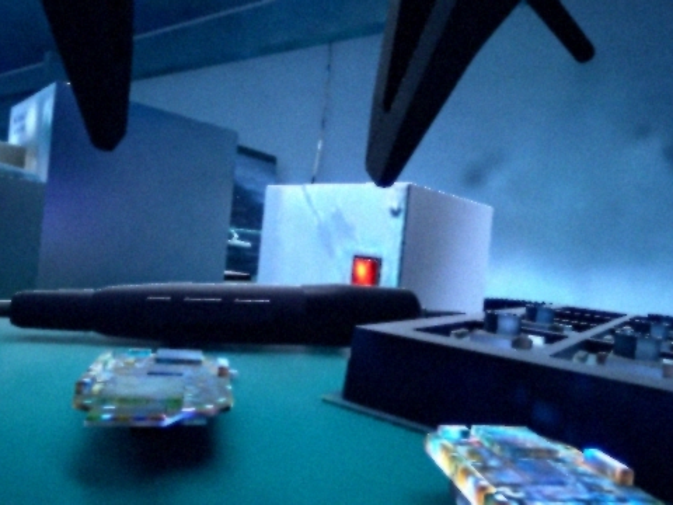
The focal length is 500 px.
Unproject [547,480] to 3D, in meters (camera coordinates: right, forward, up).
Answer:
(0.042, 0.098, -0.045)

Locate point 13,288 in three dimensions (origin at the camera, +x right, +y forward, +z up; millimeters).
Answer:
(-193, 300, -21)

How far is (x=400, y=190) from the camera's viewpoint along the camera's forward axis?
13.37 inches

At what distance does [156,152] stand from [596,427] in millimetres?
317

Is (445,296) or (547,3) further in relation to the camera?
(547,3)

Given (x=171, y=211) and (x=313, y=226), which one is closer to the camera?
(x=171, y=211)

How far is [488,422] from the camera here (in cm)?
15.4

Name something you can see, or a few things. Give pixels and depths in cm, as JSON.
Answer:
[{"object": "black electric screwdriver", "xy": [112, 306], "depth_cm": 24.2}]

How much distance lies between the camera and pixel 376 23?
765 millimetres

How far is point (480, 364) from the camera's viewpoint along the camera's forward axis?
0.159m

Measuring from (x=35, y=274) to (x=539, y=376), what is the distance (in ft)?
0.961

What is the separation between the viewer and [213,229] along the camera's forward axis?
0.389 metres

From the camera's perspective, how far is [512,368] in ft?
0.501

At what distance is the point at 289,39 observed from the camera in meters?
0.866

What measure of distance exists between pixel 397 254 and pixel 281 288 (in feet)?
0.324

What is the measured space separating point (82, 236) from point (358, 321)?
0.622 feet

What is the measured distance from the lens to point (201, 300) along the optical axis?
0.247m

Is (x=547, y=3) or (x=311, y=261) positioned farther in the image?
(x=547, y=3)
